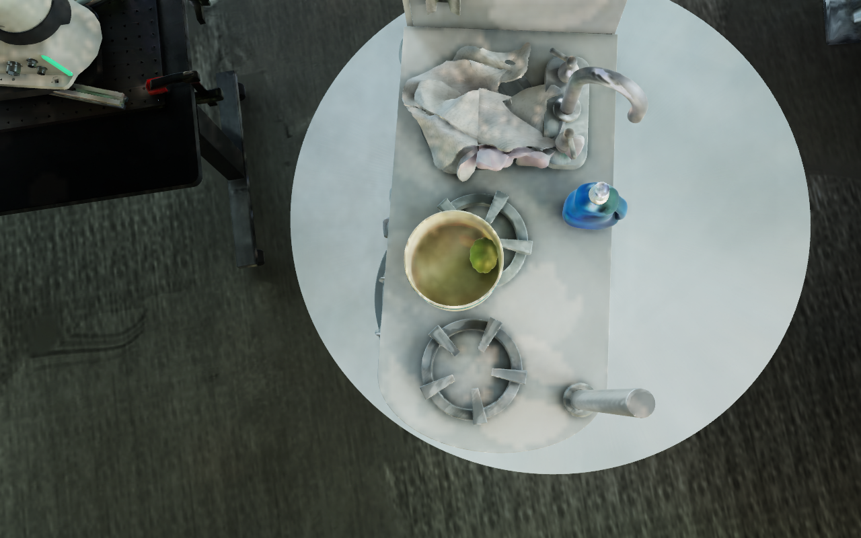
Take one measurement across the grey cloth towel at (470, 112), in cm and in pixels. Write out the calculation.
Physical size ~ 18.1 cm
Opposite edges: (417, 121), (548, 99)
Size in pixels = sqrt((548 - 417)**2 + (121 - 99)**2) = 133 px
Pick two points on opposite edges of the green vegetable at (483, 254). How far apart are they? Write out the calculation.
Physical size ~ 4.5 cm
Opposite edges: (483, 237), (483, 272)
Size in pixels = 272 - 237 = 35 px
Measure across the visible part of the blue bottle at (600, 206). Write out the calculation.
Physical size ~ 8.0 cm
Opposite edges: (564, 202), (627, 209)
Size in pixels = sqrt((627 - 564)**2 + (209 - 202)**2) = 63 px
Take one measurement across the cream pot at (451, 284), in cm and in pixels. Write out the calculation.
Physical size ~ 12.6 cm
Opposite edges: (418, 224), (489, 295)
Size in pixels = sqrt((489 - 418)**2 + (295 - 224)**2) = 100 px
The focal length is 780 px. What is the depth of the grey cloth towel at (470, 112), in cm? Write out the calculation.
Distance from the camera = focal length * physical size / size in pixels = 780 * 18.1 / 133 = 106.2 cm
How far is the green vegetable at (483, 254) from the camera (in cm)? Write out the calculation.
Distance from the camera = focal length * physical size / size in pixels = 780 * 4.5 / 35 = 100.3 cm
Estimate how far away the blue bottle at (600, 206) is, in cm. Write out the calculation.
Distance from the camera = focal length * physical size / size in pixels = 780 * 8.0 / 63 = 99.0 cm
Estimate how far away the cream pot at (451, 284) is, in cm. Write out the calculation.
Distance from the camera = focal length * physical size / size in pixels = 780 * 12.6 / 100 = 98.3 cm
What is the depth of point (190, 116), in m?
1.422
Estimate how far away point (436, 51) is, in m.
1.102
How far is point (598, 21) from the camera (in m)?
1.061
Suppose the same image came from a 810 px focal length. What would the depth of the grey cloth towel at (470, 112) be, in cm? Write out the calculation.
Distance from the camera = focal length * physical size / size in pixels = 810 * 18.1 / 133 = 110.2 cm
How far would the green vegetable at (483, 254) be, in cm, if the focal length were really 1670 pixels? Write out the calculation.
Distance from the camera = focal length * physical size / size in pixels = 1670 * 4.5 / 35 = 214.7 cm
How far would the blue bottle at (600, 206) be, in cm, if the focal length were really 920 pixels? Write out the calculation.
Distance from the camera = focal length * physical size / size in pixels = 920 * 8.0 / 63 = 116.8 cm
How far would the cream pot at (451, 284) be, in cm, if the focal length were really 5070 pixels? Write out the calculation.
Distance from the camera = focal length * physical size / size in pixels = 5070 * 12.6 / 100 = 638.8 cm
